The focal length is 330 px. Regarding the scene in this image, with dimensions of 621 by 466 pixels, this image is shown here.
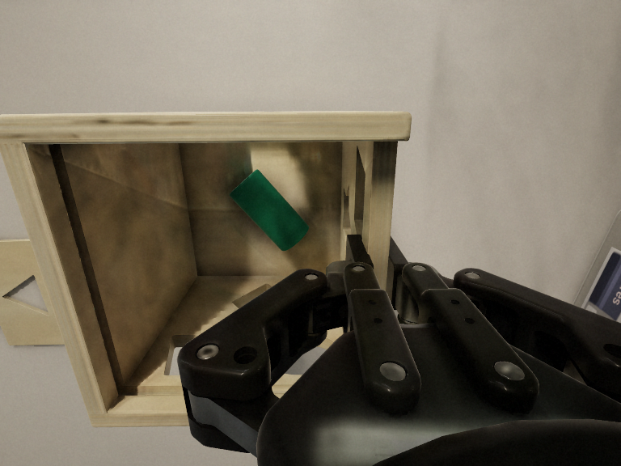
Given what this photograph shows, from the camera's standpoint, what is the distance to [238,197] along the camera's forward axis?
229 millimetres

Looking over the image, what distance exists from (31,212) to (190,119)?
69 millimetres

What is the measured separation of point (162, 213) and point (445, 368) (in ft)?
0.628

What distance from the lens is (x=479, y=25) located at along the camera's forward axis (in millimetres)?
262

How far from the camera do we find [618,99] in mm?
279

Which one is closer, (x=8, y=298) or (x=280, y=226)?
(x=280, y=226)

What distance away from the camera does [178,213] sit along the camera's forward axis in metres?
0.240

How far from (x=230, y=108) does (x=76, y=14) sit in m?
0.137

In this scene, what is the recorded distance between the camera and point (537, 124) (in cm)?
28.7

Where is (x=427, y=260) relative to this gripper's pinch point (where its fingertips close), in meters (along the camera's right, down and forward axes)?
(0.089, 0.017, 0.162)

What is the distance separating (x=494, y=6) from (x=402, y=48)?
75 millimetres

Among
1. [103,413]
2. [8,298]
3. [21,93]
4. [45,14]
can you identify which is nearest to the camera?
[103,413]

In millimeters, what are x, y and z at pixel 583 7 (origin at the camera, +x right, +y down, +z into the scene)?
(214, -176, 257)

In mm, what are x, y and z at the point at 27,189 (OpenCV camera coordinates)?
(-100, -15, 116)

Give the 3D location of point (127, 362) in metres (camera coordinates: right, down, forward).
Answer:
(-0.095, 0.068, 0.171)

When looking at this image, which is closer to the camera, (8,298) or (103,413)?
(103,413)

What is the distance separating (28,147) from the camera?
0.369ft

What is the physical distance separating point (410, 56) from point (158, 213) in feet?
0.760

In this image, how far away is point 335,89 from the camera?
0.279 metres

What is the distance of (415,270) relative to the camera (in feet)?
0.406

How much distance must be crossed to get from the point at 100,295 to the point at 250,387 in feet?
0.358

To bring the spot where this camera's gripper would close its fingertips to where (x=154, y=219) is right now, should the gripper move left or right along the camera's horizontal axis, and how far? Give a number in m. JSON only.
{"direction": "left", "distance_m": 0.126}

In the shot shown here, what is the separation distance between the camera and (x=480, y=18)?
0.260m

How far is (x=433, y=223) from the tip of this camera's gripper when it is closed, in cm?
17.5

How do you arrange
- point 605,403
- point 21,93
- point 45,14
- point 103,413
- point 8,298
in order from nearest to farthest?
point 605,403 → point 103,413 → point 45,14 → point 21,93 → point 8,298

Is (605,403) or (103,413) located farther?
(103,413)

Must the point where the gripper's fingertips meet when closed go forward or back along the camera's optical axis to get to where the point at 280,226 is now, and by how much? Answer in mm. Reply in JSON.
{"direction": "forward", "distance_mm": 63}
